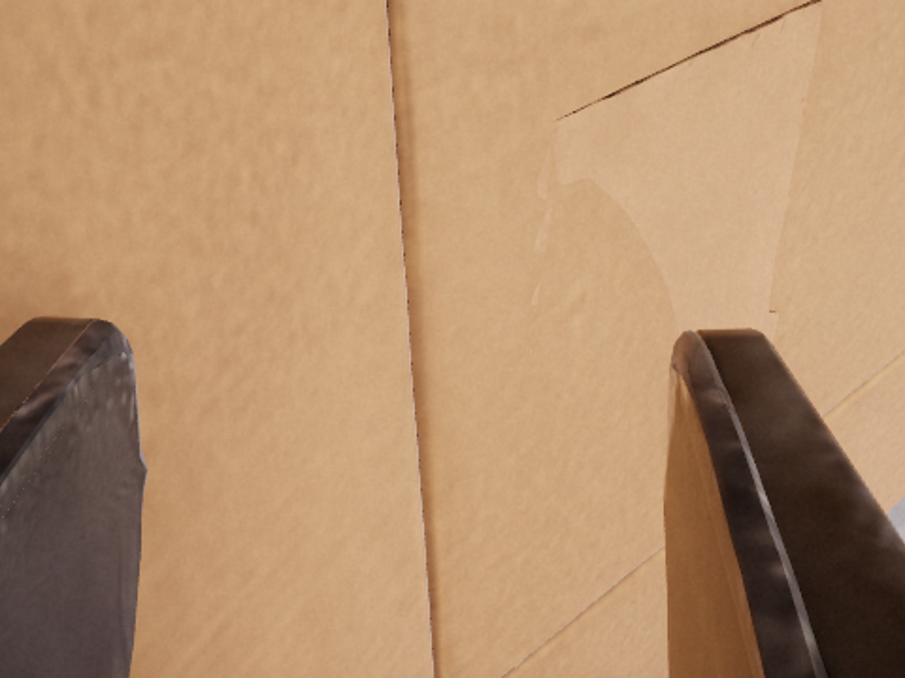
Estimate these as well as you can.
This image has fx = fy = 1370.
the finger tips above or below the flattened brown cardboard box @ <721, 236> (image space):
Below.
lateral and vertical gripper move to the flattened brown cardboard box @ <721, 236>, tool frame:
Right by 1.4 inches / down by 1.2 inches.
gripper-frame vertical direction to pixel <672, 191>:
Down.
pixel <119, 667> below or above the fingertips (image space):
Below.
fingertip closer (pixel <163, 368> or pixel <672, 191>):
Pixel <163, 368>.
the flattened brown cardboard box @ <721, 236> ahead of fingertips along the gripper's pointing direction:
4.7 inches.
